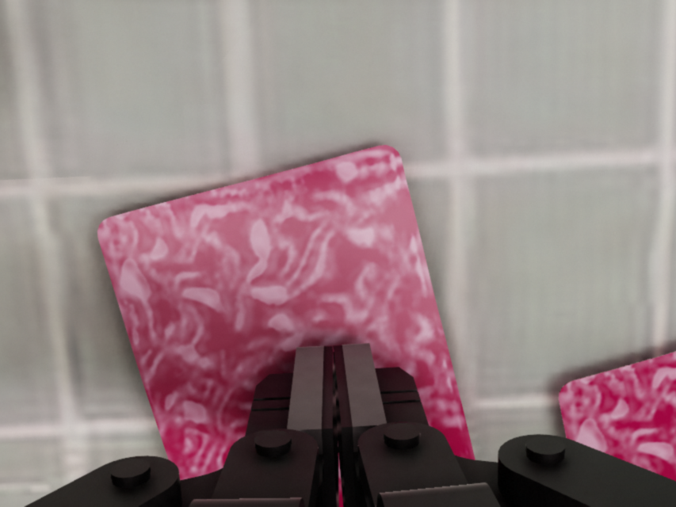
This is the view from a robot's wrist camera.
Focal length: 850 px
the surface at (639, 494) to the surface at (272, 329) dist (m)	0.077
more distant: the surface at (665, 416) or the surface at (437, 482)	surface at (665, 416)
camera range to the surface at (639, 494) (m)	0.099
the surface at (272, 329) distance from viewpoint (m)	0.158
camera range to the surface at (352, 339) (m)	0.159
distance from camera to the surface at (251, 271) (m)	0.156
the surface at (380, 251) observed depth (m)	0.156
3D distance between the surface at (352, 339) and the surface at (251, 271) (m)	0.023
